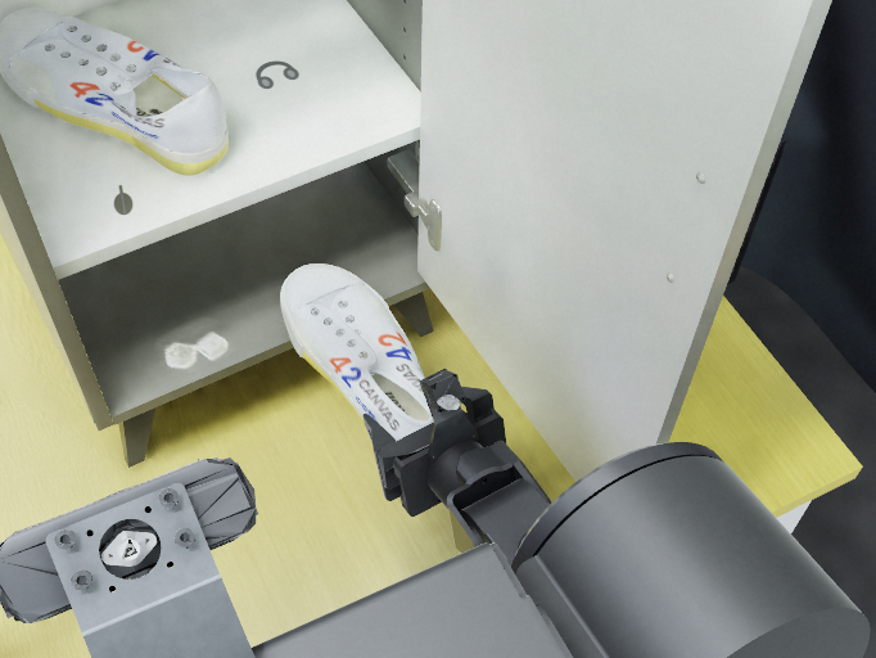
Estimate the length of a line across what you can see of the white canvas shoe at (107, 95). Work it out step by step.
True size ≈ 9.1 cm
Edges: (92, 129), (134, 39)
Size in the image = √((134 − 92)² + (129 − 39)²) = 99 px
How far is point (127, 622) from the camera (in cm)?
40.8
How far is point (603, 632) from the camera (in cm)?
46.8
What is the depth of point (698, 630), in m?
0.445
